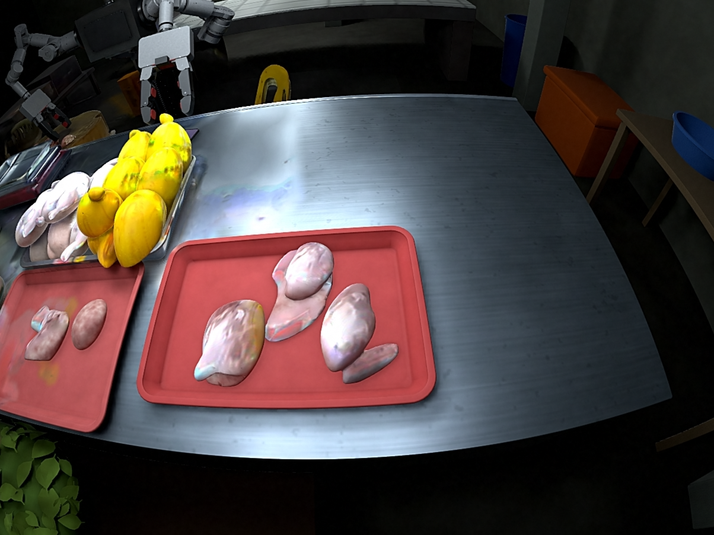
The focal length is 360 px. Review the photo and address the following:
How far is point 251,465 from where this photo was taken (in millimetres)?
1080

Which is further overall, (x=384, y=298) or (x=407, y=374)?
(x=384, y=298)

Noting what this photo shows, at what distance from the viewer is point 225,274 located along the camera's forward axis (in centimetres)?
79.9

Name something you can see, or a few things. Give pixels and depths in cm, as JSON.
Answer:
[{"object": "white lumpy food", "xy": [70, 198], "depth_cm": 75.6}, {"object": "digital weighing scale", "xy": [47, 173], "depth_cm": 106.6}, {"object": "steel tray", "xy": [156, 253], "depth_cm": 80.6}]

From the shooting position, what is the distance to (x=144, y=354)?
0.638 meters

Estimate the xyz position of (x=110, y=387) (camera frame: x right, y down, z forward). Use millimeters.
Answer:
(-501, 242, 591)

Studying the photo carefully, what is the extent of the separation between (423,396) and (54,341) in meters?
0.855

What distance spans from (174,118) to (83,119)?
0.597 m

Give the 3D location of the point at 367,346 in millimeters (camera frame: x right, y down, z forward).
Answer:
(21, 150, 682)

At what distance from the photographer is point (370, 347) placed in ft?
2.233

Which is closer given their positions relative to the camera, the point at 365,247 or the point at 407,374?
the point at 407,374

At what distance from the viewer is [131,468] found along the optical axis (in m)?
0.663

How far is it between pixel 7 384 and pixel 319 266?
92.0 cm

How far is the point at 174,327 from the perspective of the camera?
717mm

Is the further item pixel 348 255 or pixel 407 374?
pixel 348 255

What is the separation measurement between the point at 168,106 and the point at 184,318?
165.1 cm

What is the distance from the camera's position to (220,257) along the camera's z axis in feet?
2.690

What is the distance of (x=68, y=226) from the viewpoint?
2.628ft
